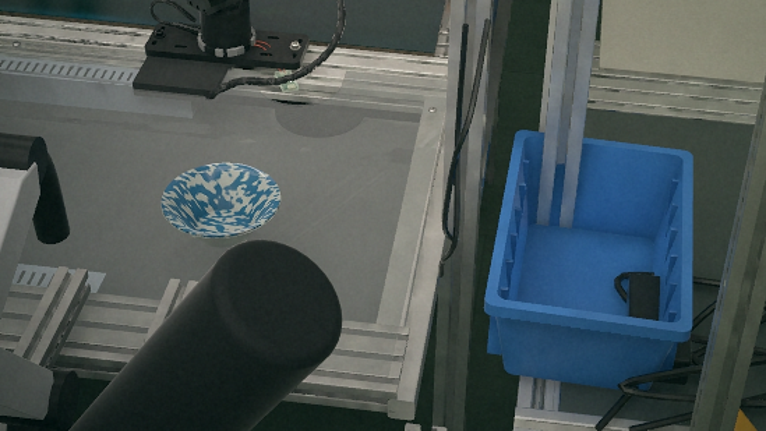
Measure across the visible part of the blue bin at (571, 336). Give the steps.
True size ≈ 18.5 cm
Edge pixels: (494, 250), (691, 275)
Size in the image = √((691 - 494)² + (275 - 250)²) = 199 px
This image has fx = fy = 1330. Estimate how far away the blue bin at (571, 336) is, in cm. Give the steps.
Distance = focal length · true size / size in the image = 1330 · 18.5 / 199 = 123.6 cm
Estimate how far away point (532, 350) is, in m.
1.240
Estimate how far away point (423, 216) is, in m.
1.465
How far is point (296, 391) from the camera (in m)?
1.278
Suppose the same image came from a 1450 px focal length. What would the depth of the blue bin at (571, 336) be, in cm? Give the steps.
Distance = focal length · true size / size in the image = 1450 · 18.5 / 199 = 134.8 cm
